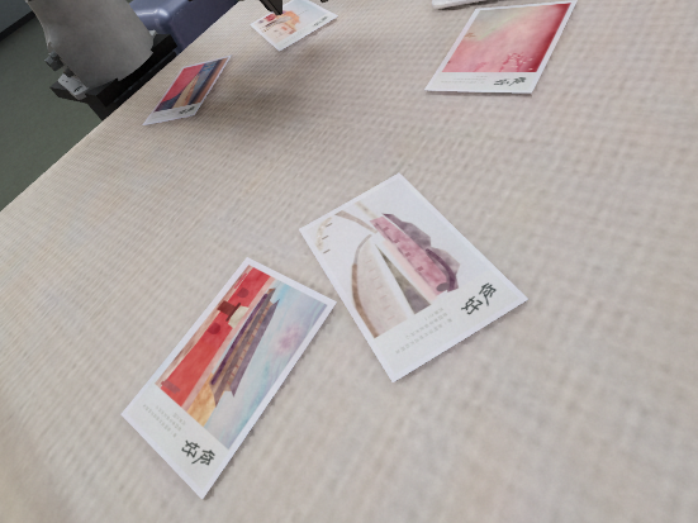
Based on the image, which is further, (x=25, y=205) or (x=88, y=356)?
(x=25, y=205)

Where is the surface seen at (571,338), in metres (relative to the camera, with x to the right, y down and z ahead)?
(0.113, 0.039, 0.230)

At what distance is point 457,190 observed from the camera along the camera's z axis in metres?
0.306

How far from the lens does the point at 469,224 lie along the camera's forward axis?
287mm

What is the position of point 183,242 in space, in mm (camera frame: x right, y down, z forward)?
(-152, -17, 356)

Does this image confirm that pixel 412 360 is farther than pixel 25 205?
No

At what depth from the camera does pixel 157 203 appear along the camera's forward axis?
0.403 meters

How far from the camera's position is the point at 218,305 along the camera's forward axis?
0.980 ft

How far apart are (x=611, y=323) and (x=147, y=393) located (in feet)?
0.920

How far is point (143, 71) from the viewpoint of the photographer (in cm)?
62.9

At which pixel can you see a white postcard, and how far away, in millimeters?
(427,271), 270 millimeters

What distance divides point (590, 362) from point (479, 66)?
0.276 m

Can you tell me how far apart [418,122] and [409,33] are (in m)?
0.161

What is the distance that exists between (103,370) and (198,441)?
0.372 ft

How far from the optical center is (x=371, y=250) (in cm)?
29.1

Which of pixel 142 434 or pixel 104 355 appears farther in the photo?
pixel 104 355

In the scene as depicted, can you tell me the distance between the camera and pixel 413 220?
0.972ft

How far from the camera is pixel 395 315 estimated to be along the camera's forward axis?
10.16 inches
